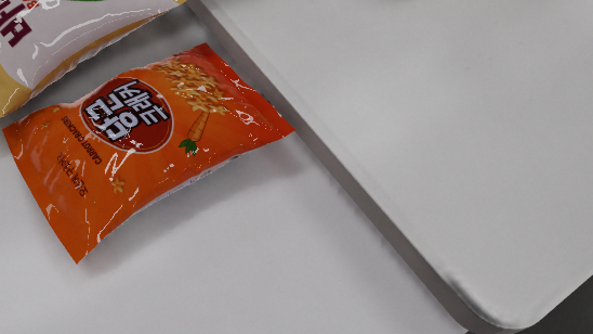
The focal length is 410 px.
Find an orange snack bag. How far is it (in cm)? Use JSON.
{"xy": [148, 149], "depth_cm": 33.4}
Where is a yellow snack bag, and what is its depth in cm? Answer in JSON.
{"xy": [65, 14], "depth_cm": 36.3}
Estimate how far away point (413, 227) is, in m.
0.331
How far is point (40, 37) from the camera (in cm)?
36.1
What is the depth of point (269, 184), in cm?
38.9
